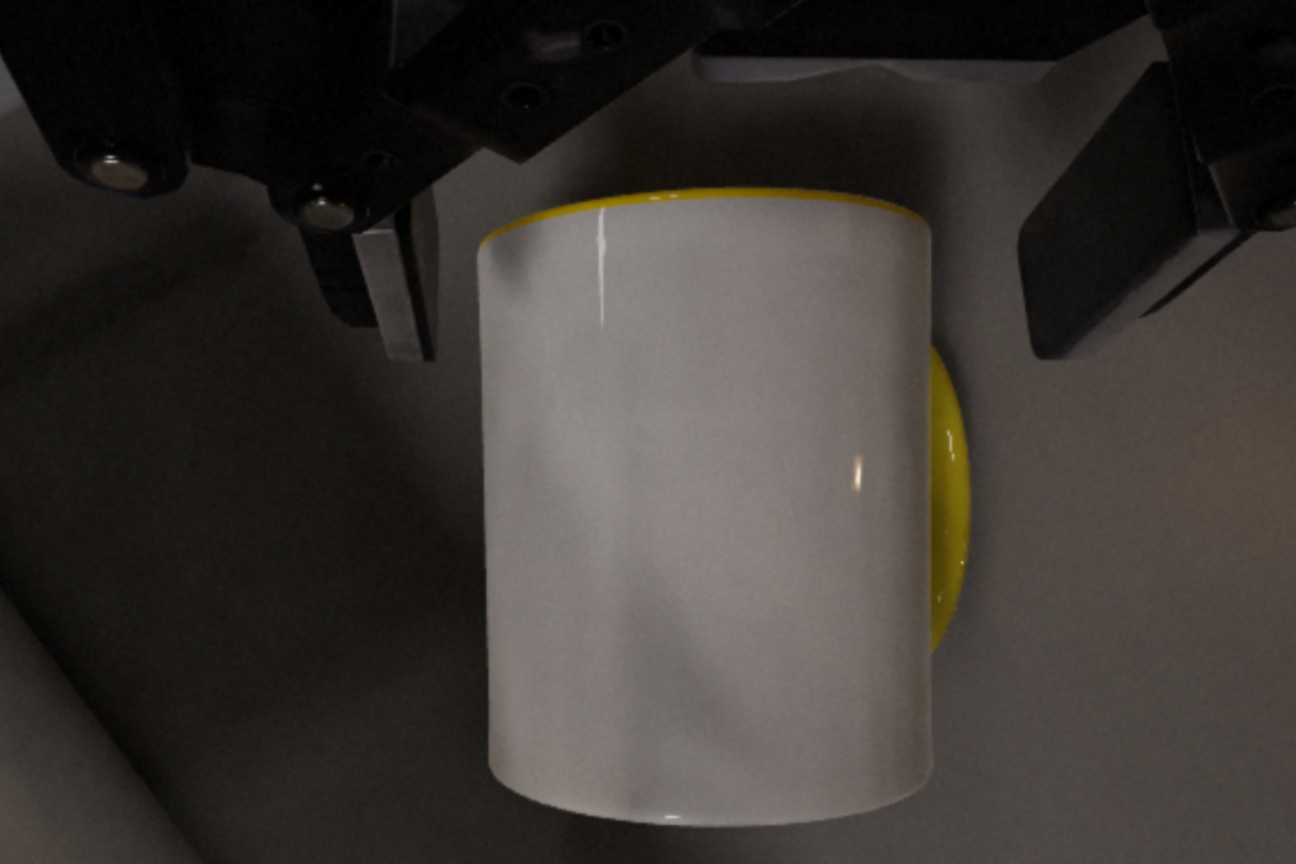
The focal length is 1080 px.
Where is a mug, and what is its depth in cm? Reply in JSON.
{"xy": [686, 452], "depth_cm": 16.1}
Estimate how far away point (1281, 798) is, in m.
0.282
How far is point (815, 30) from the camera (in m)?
0.087
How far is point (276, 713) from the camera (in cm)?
22.7
